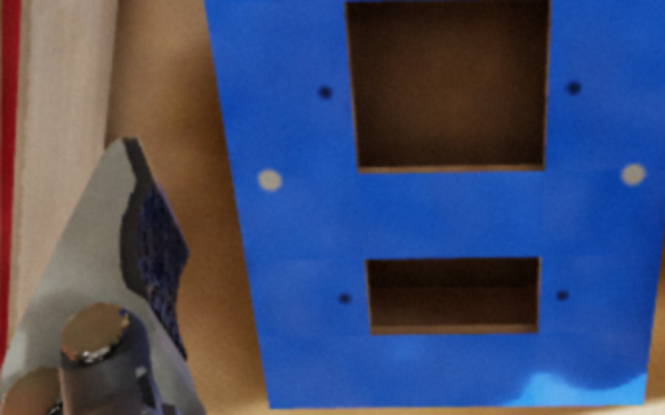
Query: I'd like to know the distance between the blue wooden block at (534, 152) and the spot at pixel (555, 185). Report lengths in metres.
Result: 0.035
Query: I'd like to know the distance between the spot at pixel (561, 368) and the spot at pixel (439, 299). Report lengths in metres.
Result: 0.039
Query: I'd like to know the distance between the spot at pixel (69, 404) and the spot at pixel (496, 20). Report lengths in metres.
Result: 0.107
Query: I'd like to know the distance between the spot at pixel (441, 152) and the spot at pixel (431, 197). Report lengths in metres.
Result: 0.035
